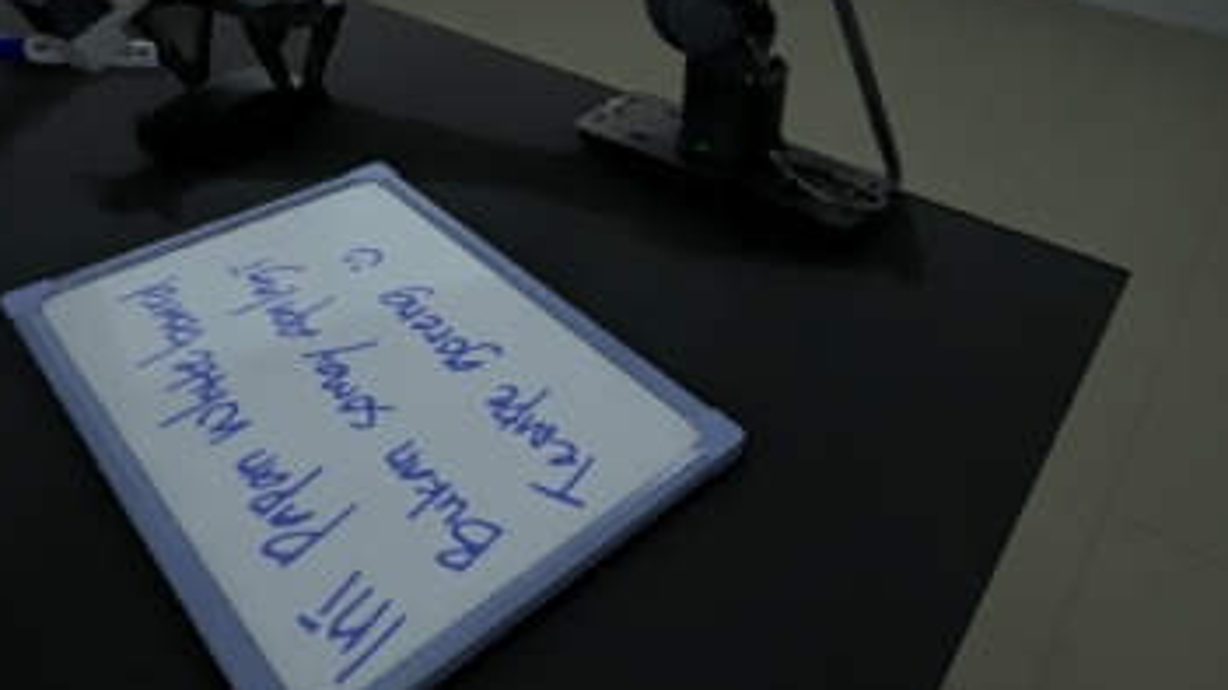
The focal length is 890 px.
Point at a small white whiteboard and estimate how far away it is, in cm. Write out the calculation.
Position in the image: (428, 439)
Opposite edges: (147, 546), (560, 297)
Apparent span = √((560 − 147)² + (546 − 297)²) = 482 px
Physical span ≈ 19.5 cm
Distance = focal length × physical span / apparent span = 890 × 19.5 / 482 = 36.0 cm
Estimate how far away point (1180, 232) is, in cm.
194.7
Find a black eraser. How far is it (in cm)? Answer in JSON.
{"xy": [246, 99], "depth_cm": 56.2}
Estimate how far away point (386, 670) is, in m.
0.287
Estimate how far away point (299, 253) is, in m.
0.464
